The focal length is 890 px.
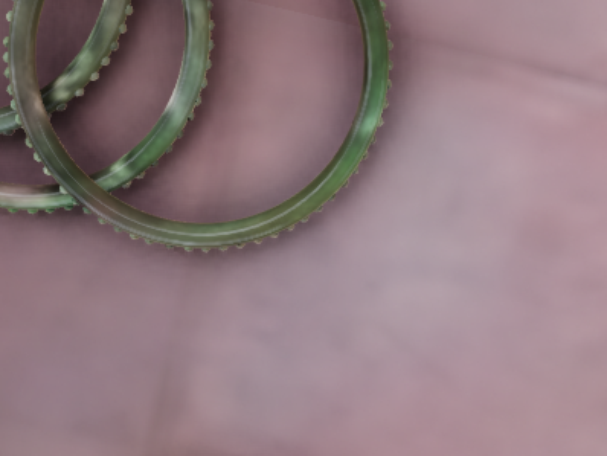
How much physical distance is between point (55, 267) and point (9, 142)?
0.021m

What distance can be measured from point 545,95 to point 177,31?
0.057 metres

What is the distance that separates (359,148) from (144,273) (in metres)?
0.040

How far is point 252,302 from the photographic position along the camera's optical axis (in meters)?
0.142

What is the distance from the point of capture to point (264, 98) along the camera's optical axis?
136 millimetres

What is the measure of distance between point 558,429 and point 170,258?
0.068 metres

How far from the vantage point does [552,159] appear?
0.448 ft

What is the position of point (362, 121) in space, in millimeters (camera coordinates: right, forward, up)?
(9, 131, 16)

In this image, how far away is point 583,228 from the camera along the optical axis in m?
0.138

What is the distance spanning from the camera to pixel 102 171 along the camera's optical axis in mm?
134

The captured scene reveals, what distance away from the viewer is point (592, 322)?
0.461ft

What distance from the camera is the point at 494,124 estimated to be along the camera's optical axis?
0.446ft

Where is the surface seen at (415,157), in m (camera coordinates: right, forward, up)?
(0.017, 0.137, 0.011)

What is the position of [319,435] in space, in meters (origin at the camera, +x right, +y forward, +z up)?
(0.003, 0.145, -0.034)

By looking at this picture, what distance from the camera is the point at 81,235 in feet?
0.463

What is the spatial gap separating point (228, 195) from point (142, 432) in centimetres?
4.2

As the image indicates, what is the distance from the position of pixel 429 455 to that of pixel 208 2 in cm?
7.9

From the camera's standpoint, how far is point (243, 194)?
0.456ft
